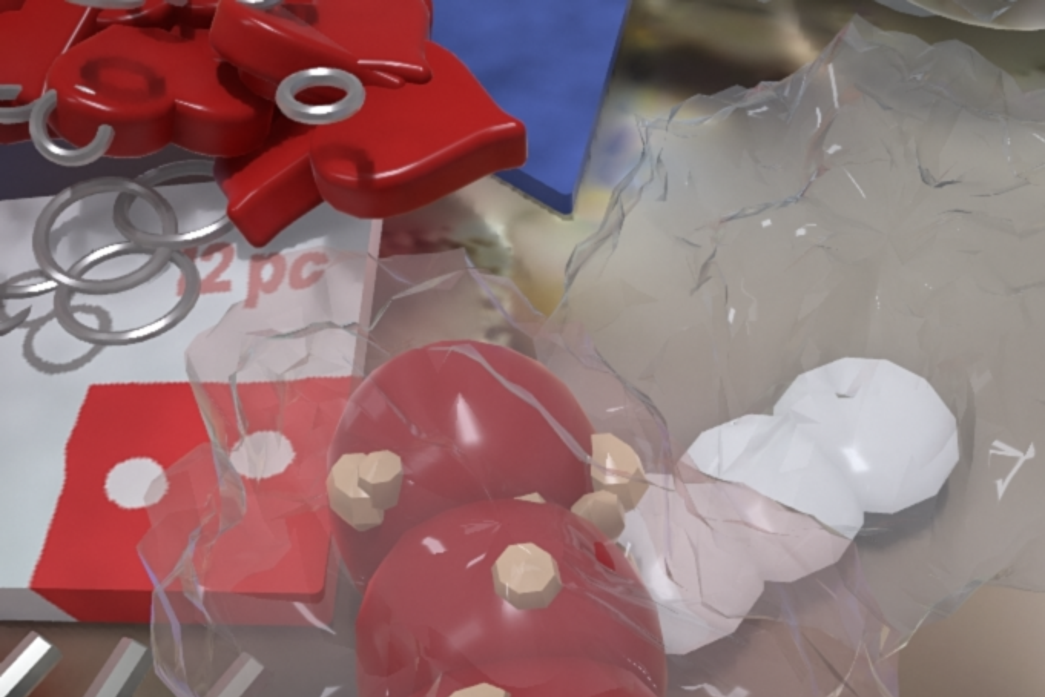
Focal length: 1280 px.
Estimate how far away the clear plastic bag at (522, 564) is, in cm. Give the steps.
Physical span ≈ 5.9 cm
Opposite edges: (144, 564), (860, 564)
Span in pixels = 860 − 144 = 716 px
Depth = focal length × physical span / span in pixels = 1280 × 5.9 / 716 = 10.5 cm
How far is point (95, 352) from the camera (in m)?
0.153
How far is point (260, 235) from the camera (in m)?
0.161
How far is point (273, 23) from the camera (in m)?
0.156
